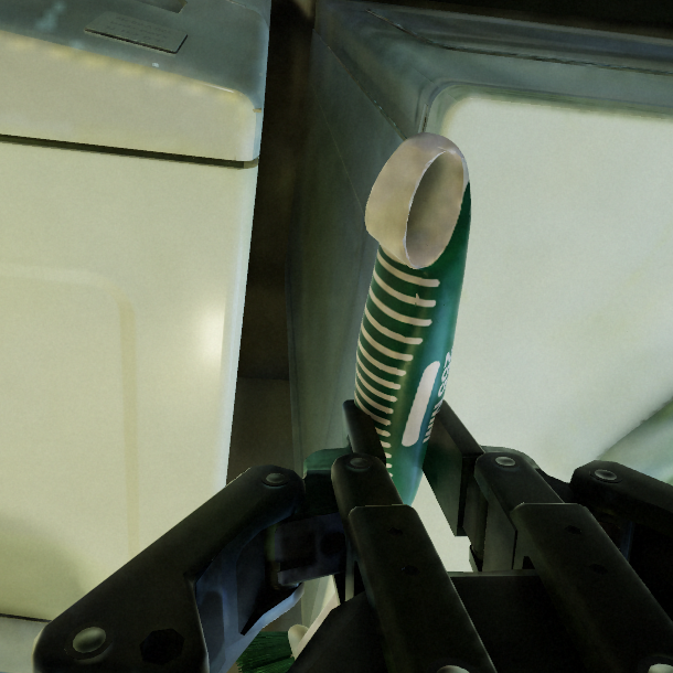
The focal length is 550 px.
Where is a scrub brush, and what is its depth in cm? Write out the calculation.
Pixel: (408, 374)
Endpoints: (364, 312), (456, 323)
Apparent size = sqrt((456 - 364)**2 + (323 - 312)**2) = 93 px
Actual size ~ 2.3 cm
Distance = focal length * actual size / apparent size = 550 * 2.3 / 93 = 13.6 cm
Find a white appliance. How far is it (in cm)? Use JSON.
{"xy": [497, 43], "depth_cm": 48.7}
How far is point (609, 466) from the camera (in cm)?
11.6
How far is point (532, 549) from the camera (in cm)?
8.9
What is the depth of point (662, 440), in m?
0.36
